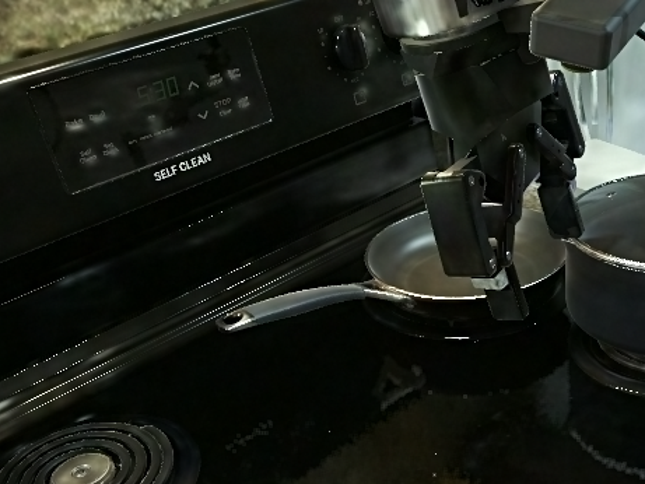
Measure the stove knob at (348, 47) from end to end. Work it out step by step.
Real size ≈ 4.9 cm
Endpoints: (347, 25), (351, 72)
Size in pixels = √((351 - 347)² + (72 - 25)²) = 47 px
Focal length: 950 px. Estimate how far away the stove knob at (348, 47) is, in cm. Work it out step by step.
Depth = focal length × real size / size in pixels = 950 × 4.9 / 47 = 99.0 cm
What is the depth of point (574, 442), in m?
0.776
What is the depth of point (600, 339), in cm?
85.4
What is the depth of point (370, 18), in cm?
105.9
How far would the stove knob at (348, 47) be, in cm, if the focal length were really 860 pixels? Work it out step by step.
Depth = focal length × real size / size in pixels = 860 × 4.9 / 47 = 89.7 cm
